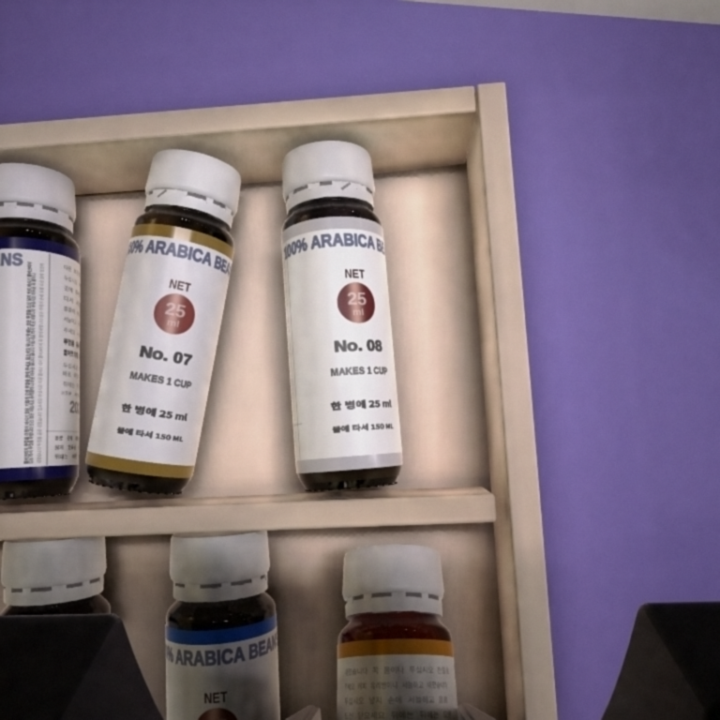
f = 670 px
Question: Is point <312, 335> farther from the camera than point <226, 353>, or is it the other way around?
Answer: point <226, 353>

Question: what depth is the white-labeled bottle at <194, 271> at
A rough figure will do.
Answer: approx. 15cm

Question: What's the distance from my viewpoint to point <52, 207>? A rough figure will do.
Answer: approx. 16cm

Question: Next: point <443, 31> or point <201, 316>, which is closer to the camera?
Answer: point <201, 316>

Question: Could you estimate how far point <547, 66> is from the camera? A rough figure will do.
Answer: approx. 18cm

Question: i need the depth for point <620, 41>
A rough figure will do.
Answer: approx. 18cm

